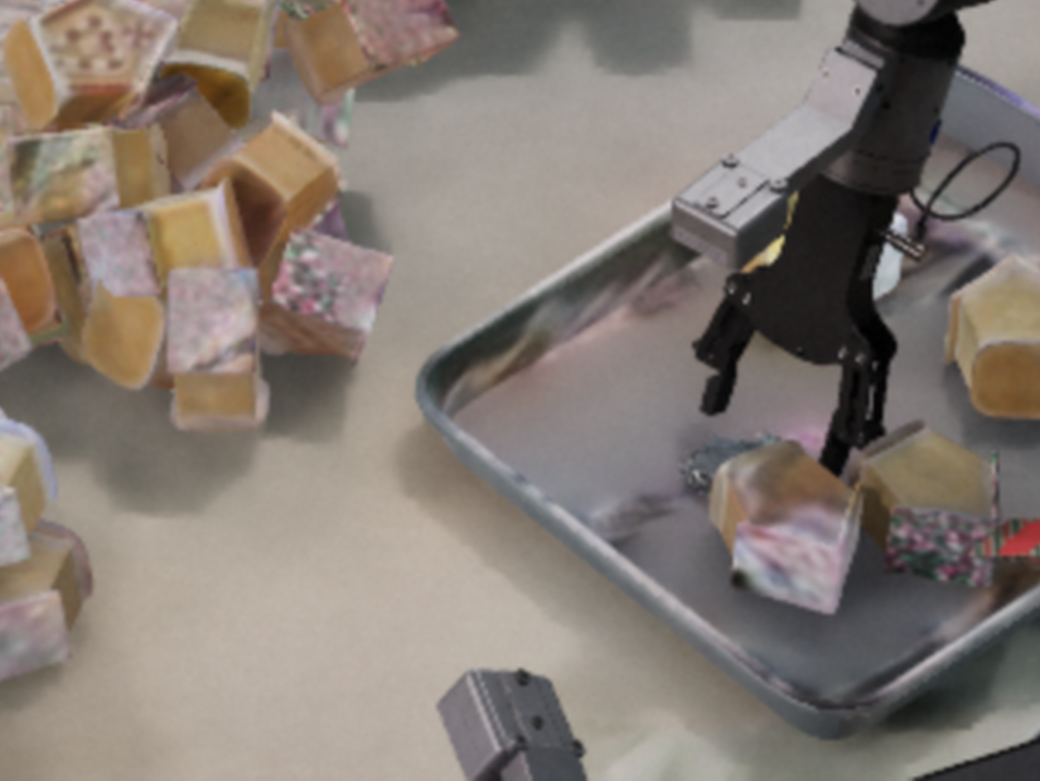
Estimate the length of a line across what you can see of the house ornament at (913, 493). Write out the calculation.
Physical size ≈ 9.5 cm
Edge pixels: (856, 453), (1011, 562)
Apparent size = √((1011 - 856)² + (562 - 453)²) = 189 px
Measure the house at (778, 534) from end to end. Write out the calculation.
Physical size ≈ 7.9 cm
Edge pixels: (762, 596), (803, 446)
Apparent size = √((803 - 762)² + (596 - 446)²) = 156 px
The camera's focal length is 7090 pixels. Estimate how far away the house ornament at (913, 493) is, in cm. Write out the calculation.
Distance = focal length · physical size / apparent size = 7090 · 9.5 / 189 = 356.4 cm
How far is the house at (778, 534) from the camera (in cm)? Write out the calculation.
Distance = focal length · physical size / apparent size = 7090 · 7.9 / 156 = 359.0 cm
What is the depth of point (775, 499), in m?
3.475
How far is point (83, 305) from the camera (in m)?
3.574
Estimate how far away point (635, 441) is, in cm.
357.1
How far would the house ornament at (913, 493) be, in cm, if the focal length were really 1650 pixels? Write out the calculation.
Distance = focal length · physical size / apparent size = 1650 · 9.5 / 189 = 82.9 cm
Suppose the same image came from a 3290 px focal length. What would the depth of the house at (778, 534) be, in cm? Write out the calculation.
Distance = focal length · physical size / apparent size = 3290 · 7.9 / 156 = 166.6 cm
